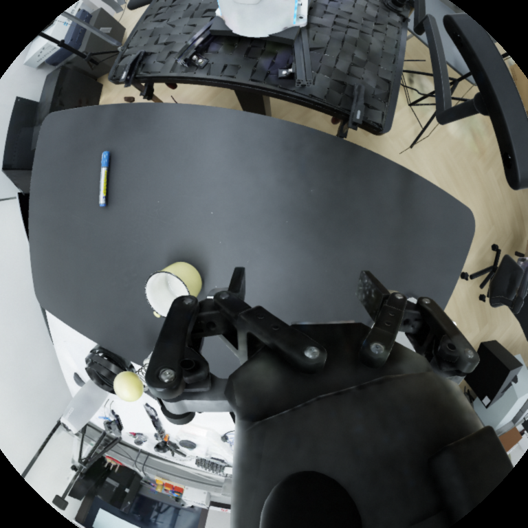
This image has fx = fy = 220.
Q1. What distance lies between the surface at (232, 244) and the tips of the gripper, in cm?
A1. Distance is 27.4 cm.

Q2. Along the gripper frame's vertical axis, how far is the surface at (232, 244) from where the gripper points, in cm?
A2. It's 6.3 cm down.

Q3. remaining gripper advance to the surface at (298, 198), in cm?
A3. Approximately 25.5 cm.

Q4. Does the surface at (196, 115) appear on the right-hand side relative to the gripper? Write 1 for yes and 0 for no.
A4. 0

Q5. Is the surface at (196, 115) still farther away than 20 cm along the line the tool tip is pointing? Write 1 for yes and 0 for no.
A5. 1

